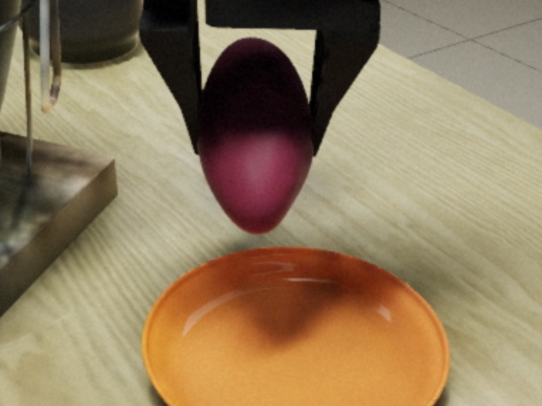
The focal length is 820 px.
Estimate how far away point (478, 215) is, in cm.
53.2
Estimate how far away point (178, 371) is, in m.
0.40
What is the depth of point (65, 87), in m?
0.66
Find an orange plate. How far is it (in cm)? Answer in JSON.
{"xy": [310, 351], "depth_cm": 42.1}
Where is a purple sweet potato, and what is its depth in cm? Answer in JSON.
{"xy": [271, 131], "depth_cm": 36.9}
